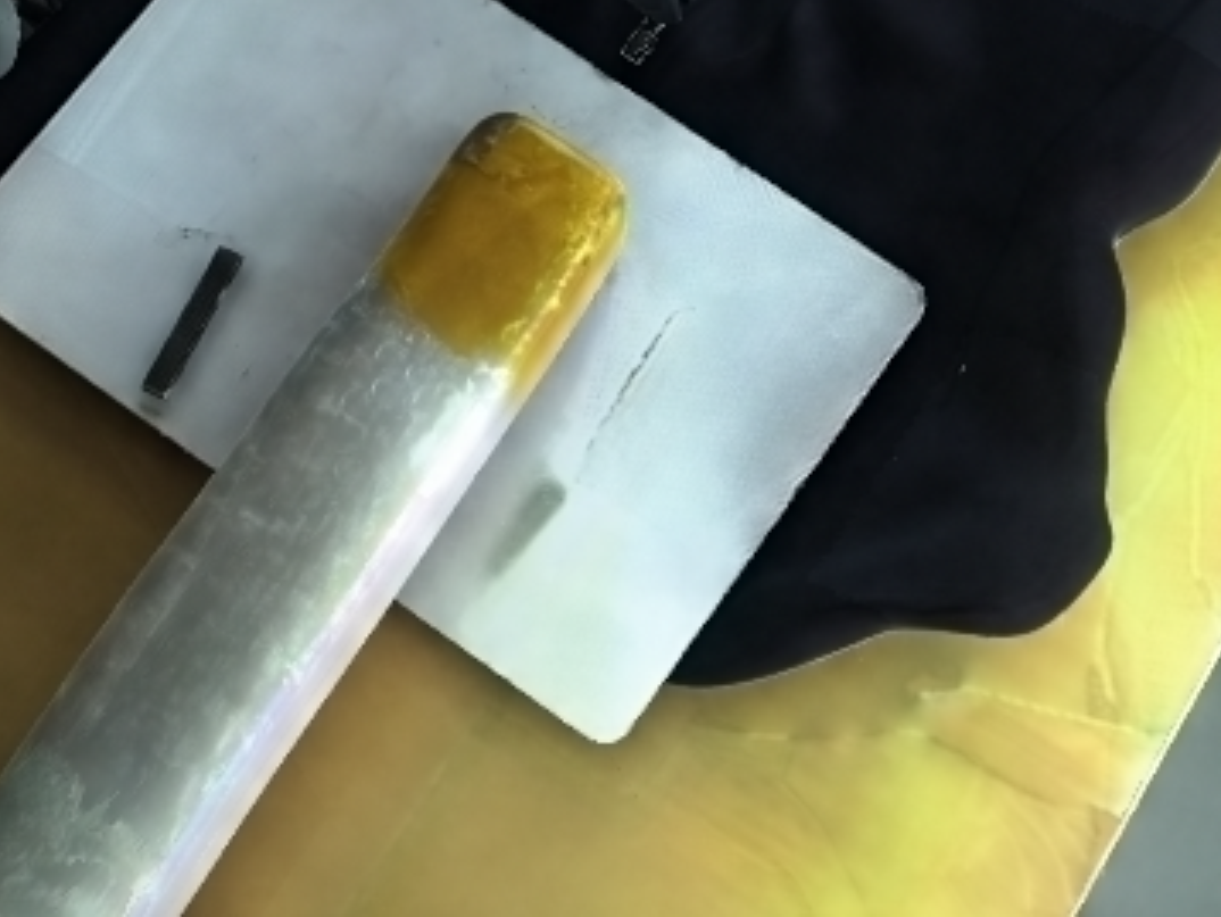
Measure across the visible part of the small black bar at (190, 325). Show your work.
Actual span ≈ 5.8 cm
Opposite edges: (152, 395), (231, 252)
Span in pixels = sqrt((231 - 152)^2 + (395 - 252)^2) = 163 px
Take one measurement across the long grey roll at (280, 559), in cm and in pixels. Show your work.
Actual span ≈ 7.1 cm
Opposite edges: (194, 500), (374, 624)
Span in pixels = sqrt((374 - 194)^2 + (624 - 500)^2) = 219 px
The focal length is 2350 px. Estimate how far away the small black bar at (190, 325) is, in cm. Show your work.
Distance = focal length * actual span / span in pixels = 2350 * 5.8 / 163 = 83.6 cm
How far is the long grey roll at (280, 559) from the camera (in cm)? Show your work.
Distance = focal length * actual span / span in pixels = 2350 * 7.1 / 219 = 76.2 cm
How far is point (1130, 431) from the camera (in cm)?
84.8
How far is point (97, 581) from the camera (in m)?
0.819
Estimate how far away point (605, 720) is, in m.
0.790
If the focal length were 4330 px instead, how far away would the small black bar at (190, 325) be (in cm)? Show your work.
Distance = focal length * actual span / span in pixels = 4330 * 5.8 / 163 = 154.1 cm
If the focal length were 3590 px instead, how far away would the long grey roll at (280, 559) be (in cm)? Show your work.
Distance = focal length * actual span / span in pixels = 3590 * 7.1 / 219 = 116.4 cm
